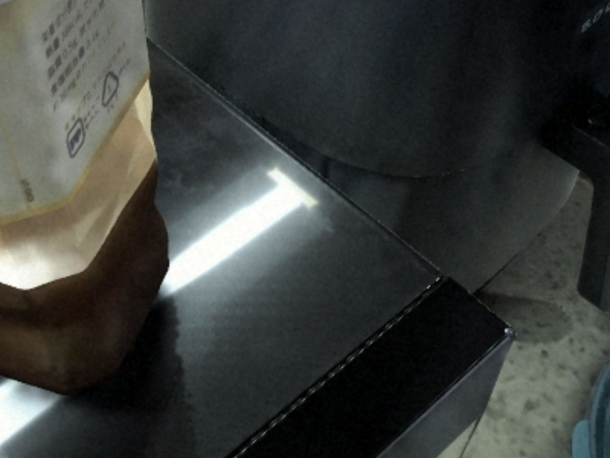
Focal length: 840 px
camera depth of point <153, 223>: 218 mm
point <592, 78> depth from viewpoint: 485 mm
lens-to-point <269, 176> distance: 275 mm
